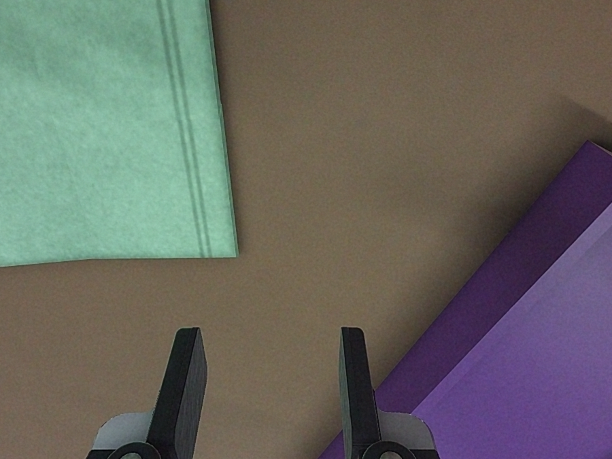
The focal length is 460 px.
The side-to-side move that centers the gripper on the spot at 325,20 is 0.7 in right.
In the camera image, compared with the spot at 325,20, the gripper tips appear lower.
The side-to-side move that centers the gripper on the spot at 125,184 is 2.9 in left.
